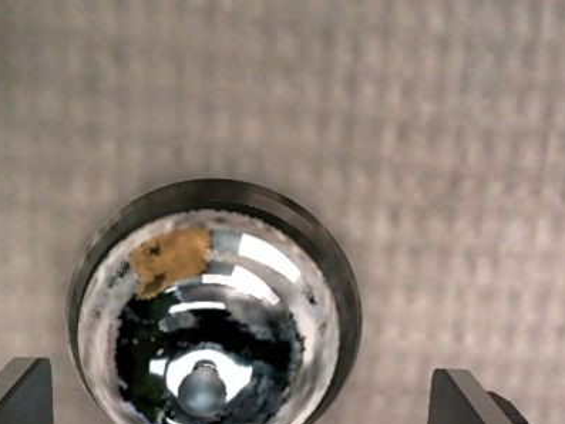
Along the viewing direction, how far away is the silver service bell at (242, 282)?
148 mm
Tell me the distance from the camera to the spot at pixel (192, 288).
146 mm
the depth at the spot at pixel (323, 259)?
173 mm
